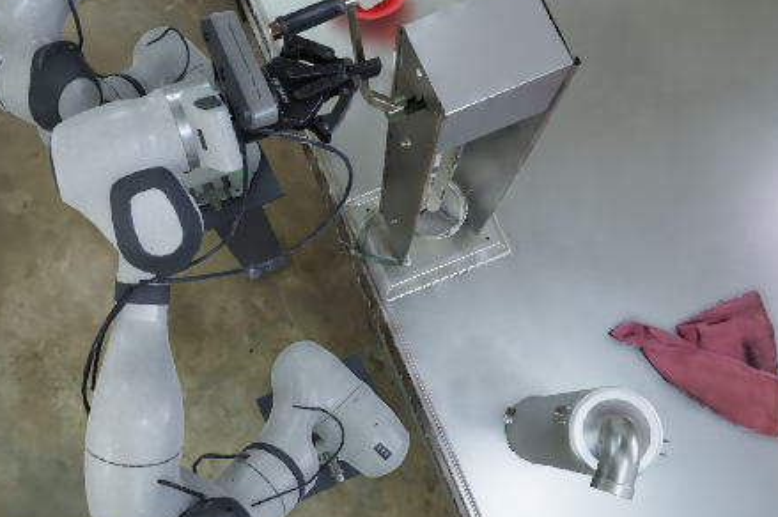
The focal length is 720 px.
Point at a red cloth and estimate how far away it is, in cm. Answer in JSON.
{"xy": [706, 365], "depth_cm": 146.8}
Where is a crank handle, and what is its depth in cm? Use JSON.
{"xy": [279, 29], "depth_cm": 72.9}
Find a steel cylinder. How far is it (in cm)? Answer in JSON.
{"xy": [601, 450], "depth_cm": 98.5}
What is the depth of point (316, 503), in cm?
224.5
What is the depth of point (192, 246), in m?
0.751
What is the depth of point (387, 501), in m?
2.233
